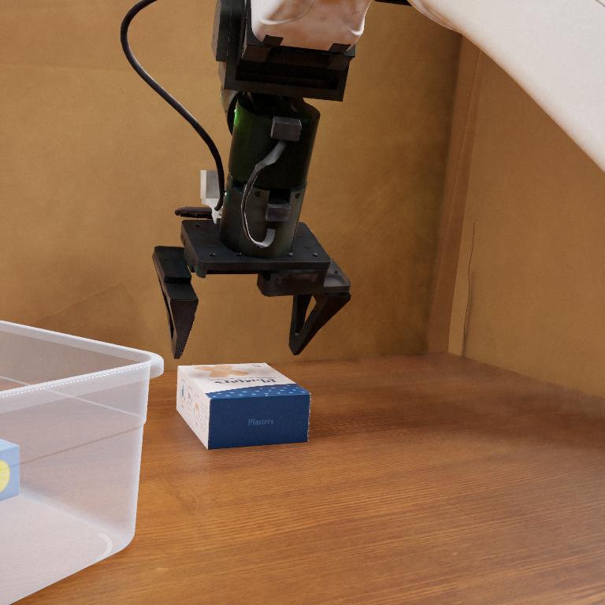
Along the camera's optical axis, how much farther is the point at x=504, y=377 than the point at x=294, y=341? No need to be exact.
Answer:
20 cm
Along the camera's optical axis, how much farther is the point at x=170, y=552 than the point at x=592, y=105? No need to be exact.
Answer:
25 cm
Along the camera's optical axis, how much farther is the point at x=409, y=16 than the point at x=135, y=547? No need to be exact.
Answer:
46 cm
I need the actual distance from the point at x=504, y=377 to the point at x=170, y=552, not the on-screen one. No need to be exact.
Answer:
54 cm
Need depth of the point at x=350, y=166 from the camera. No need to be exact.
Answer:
84 cm
